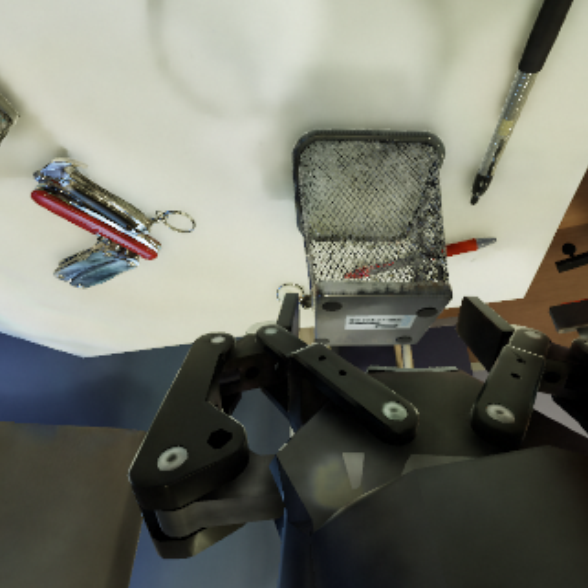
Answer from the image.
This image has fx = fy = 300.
The tipped mesh bin at column 407, row 303 measures 7 cm across.
From the viewpoint of this photo, the metal multitool at column 92, row 259 is 27 cm away.
The overall length of the tipped mesh bin at column 407, row 303 works out to 13 cm.
The tipped mesh bin at column 407, row 303 appears at a camera distance of 15 cm.
The straight-line distance between the metal multitool at column 92, row 259 and the tipped mesh bin at column 407, row 303 is 28 cm.
